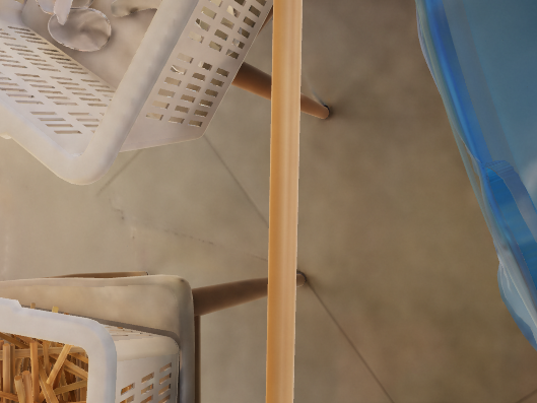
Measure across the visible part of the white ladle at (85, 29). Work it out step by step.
Real size ≈ 7.2 cm
Opposite edges: (51, 16), (109, 39)
Size in pixels = √((109 − 51)² + (39 − 16)²) = 62 px
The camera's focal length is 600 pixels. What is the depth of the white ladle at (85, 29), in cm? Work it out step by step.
Distance = focal length × real size / size in pixels = 600 × 7.2 / 62 = 69.7 cm
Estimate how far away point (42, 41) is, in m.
0.78
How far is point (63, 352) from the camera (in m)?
0.62
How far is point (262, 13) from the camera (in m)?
0.65
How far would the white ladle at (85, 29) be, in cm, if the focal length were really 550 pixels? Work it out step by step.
Distance = focal length × real size / size in pixels = 550 × 7.2 / 62 = 63.9 cm
